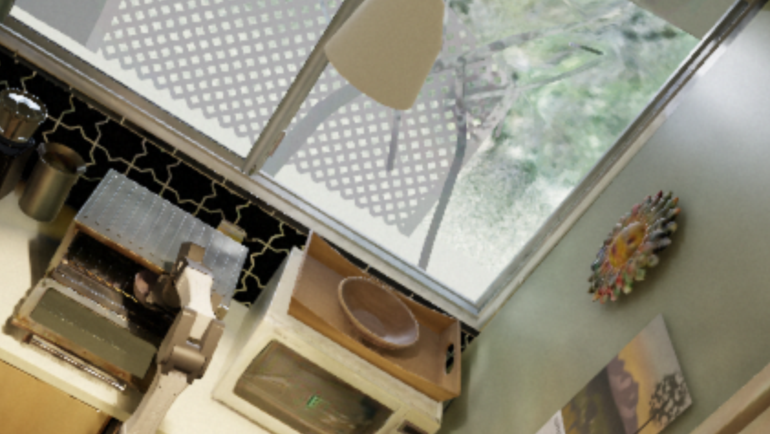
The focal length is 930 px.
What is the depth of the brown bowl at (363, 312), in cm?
250.0
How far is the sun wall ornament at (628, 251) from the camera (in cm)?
204.0
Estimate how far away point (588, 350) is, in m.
2.122
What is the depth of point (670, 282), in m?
1.954
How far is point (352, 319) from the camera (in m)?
2.333
